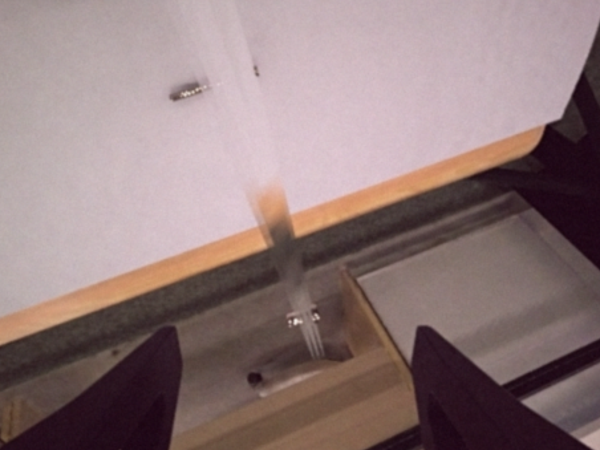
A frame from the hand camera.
Give me the depth of the surface at [39, 218]. [inches] Use a full sentence. Answer: The camera is separated from the surface at [39, 218] by 14.7 inches.
How far back from the lens is the surface at [478, 227]? [inches] Use a full sentence. Answer: The estimated depth of the surface at [478, 227] from the camera is 73.5 inches.
the depth at the surface at [20, 47]? [inches] Use a full sentence. Answer: The depth at the surface at [20, 47] is 11.3 inches.
